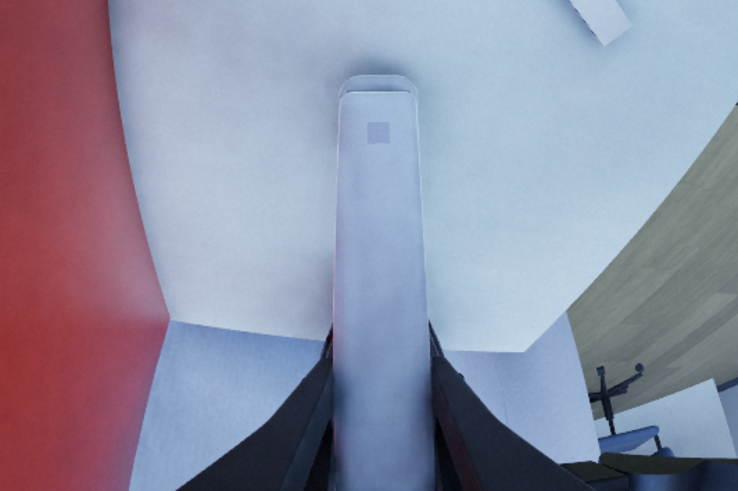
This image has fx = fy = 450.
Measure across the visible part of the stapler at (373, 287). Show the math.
Actual size ≈ 2.2 cm
Opposite edges: (333, 288), (427, 286)
Size in pixels = √((427 - 333)² + (288 - 286)²) = 94 px
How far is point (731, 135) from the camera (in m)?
1.158
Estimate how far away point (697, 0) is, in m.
0.129
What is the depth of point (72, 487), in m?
0.121
